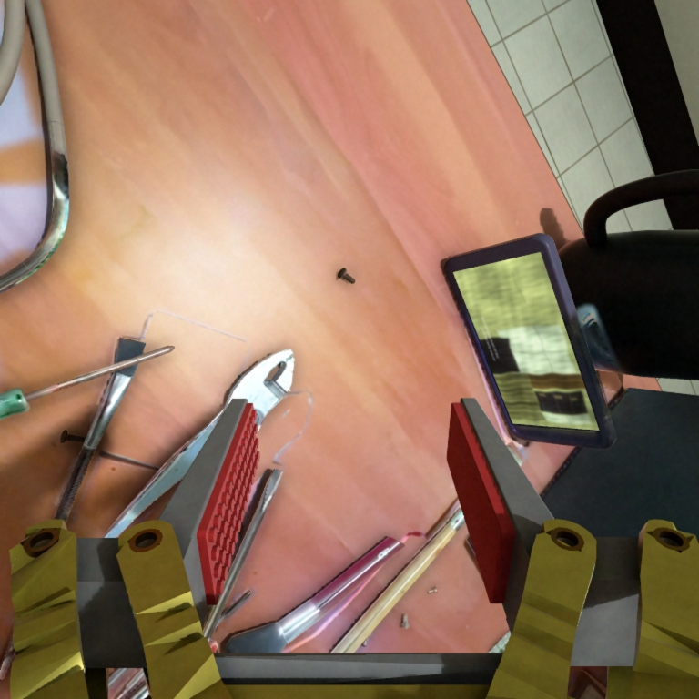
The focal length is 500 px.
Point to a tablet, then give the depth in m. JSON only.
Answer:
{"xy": [521, 272], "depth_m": 0.325}

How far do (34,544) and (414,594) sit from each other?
335mm

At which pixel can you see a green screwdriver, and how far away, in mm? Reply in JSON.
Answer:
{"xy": [18, 399], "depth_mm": 244}

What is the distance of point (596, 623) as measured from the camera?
9.6cm

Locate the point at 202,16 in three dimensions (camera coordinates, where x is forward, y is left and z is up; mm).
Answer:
(289, 85, 192)

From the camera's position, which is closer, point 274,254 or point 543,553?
point 543,553

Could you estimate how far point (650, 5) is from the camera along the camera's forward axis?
4.613 feet

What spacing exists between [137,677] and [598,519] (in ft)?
1.082

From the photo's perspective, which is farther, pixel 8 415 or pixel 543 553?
pixel 8 415

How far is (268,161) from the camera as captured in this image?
31.0 centimetres

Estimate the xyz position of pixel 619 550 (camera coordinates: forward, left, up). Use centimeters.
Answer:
(9.8, -5.3, -3.9)

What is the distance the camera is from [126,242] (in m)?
0.276

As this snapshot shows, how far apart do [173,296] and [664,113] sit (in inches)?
70.36

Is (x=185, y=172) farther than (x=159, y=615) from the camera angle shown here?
Yes

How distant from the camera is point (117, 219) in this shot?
0.273 meters

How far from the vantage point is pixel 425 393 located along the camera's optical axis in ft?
1.221

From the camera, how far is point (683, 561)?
90 millimetres

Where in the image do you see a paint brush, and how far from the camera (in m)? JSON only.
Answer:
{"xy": [379, 609], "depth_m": 0.350}

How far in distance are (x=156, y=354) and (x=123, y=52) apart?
16.5 cm

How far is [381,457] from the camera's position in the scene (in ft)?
1.172

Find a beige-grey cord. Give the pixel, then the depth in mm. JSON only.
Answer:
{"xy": [11, 45], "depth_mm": 204}
